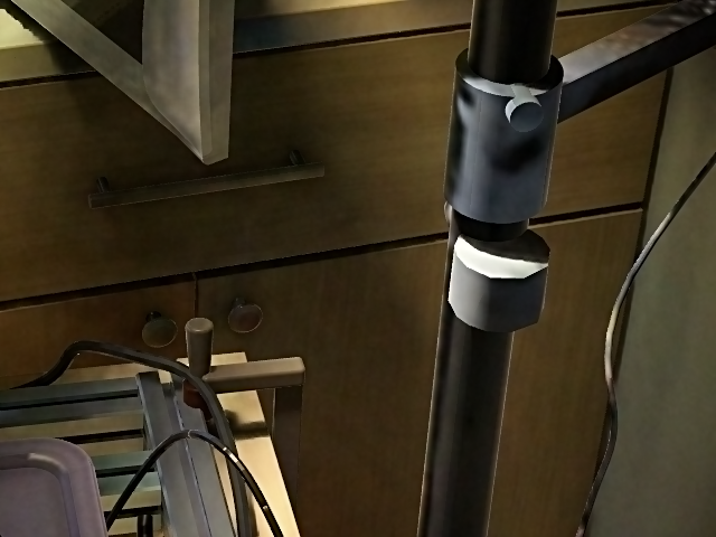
between the point at x=191, y=73 and the point at x=336, y=314 which is further from camera
Reply in plain English.
The point at x=336, y=314, I'd say.

Give me the range from the camera to the point at x=702, y=163. Reply in plain English.
Roughly 1.86 m.

how far away is the point at x=27, y=9 from the camera in this shot
Reply in plain English.
Its depth is about 1.63 m.

How far back from the lens is the point at x=16, y=461? Reply in plain English.
About 1.21 m from the camera.

What's the depth of the point at x=657, y=394 in this frame? Reply in plain English.
Somewhere near 2.02 m.

